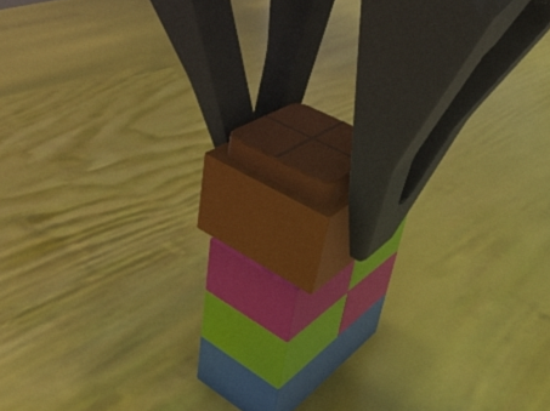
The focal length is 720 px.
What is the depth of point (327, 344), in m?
0.230
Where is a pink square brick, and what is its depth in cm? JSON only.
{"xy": [366, 291], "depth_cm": 23.9}
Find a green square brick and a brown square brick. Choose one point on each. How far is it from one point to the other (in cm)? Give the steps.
Green square brick: at (249, 347), depth ~ 21.4 cm
Brown square brick: at (262, 203), depth ~ 14.5 cm
Offset in the image plane ~ 4.4 cm
Depth offset = 21.4 - 14.5 = 6.9 cm
Distance = sqrt(offset in the image plane**2 + depth offset**2) = sqrt(4.4**2 + 6.9**2) = 8.2 cm
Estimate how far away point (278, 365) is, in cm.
20.8
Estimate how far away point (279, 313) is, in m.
0.200
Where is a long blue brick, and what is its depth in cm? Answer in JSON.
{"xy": [243, 393], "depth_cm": 22.4}
